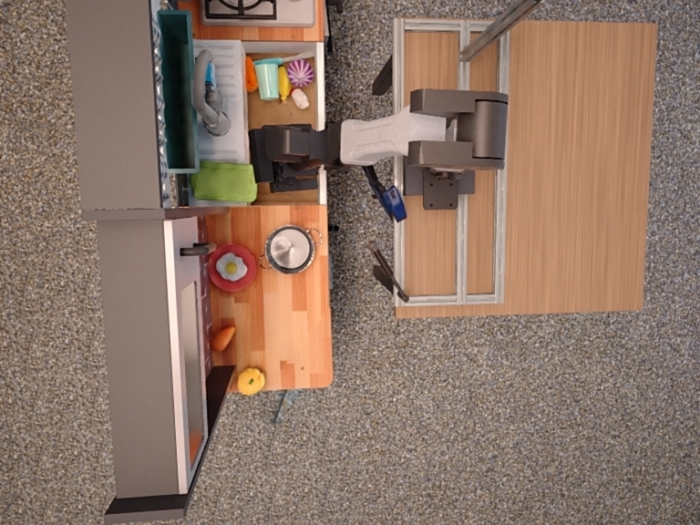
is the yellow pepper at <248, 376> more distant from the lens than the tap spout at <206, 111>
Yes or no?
yes
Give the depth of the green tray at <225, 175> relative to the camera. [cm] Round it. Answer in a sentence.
The camera sees the green tray at <225, 175> at a depth of 105 cm.
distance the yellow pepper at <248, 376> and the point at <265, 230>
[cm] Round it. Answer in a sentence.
A string stretched from the yellow pepper at <248, 376> to the point at <265, 230> would measure 30 cm.
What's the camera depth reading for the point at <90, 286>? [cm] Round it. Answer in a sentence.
The distance between the lens and the point at <90, 286> is 156 cm.
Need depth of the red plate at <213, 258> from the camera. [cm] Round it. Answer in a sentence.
From where the picture was taken, the red plate at <213, 258> is about 106 cm away.
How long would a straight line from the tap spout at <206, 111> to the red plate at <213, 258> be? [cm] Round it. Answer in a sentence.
The 3D distance between the tap spout at <206, 111> and the red plate at <213, 258> comes to 31 cm.
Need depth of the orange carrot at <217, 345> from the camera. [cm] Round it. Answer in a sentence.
The camera is separated from the orange carrot at <217, 345> by 106 cm.
